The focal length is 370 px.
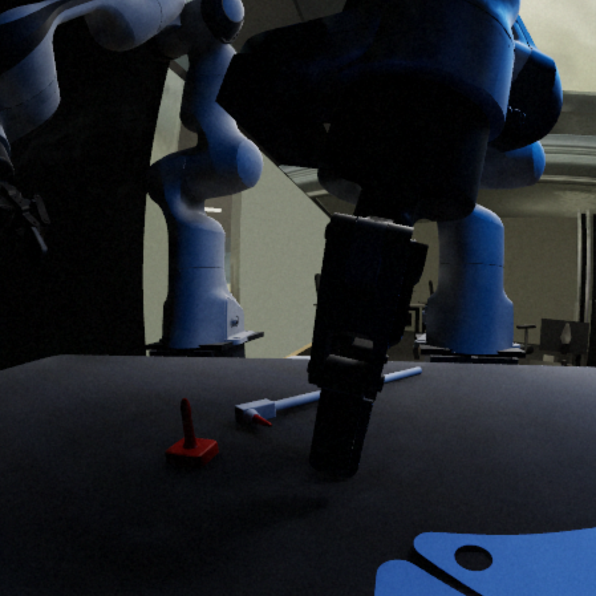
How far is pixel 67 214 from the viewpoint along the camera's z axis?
4.591 feet

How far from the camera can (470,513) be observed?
0.123 metres

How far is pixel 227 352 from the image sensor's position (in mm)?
676

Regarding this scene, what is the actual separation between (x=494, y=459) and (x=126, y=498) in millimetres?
198

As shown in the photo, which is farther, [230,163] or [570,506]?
[230,163]

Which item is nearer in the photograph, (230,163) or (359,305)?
(359,305)

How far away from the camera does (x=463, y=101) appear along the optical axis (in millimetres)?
127

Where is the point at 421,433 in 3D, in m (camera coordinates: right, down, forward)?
(0.080, 0.088, 0.219)

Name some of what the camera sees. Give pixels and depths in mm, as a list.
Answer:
- white stick (256, 408): 255 mm
- red peg (186, 447): 193 mm

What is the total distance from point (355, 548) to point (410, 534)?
24mm

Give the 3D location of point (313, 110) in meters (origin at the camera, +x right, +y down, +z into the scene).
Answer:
(0.004, -0.095, 0.172)

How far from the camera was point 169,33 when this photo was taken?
22.75 inches

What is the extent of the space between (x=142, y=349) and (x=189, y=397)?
1.788 meters

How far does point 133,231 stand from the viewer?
1.862 metres

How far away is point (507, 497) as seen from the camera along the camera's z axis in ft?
0.424

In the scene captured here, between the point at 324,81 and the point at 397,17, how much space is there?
0.047 meters

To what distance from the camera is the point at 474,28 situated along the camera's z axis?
117 mm

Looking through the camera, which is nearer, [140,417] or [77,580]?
[77,580]
